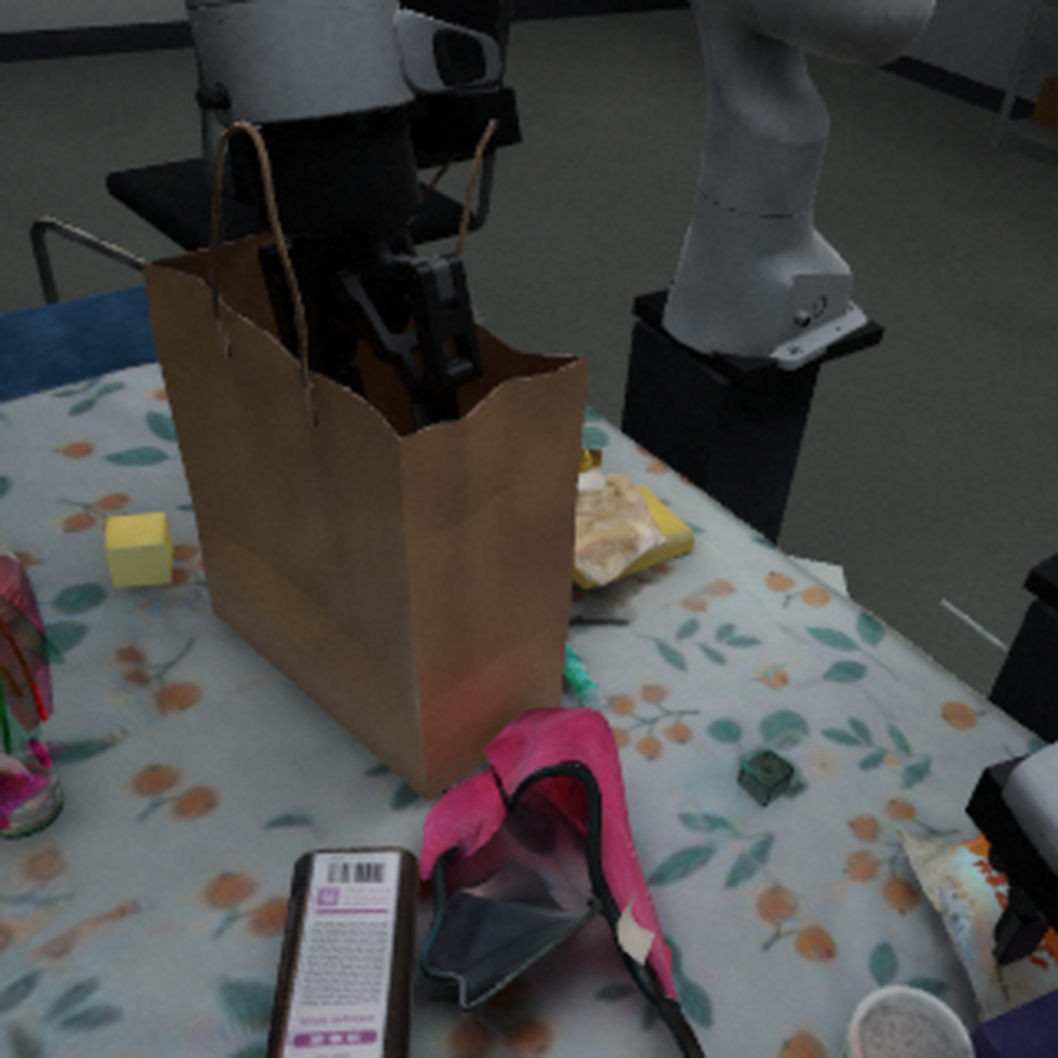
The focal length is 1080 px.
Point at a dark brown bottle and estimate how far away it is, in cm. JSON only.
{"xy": [342, 897], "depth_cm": 51.7}
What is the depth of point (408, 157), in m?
0.490
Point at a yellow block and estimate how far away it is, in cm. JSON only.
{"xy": [137, 557], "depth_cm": 70.2}
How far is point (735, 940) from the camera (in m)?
0.570
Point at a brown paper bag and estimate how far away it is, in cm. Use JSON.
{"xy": [414, 649], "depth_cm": 53.2}
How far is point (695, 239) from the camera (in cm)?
102.1
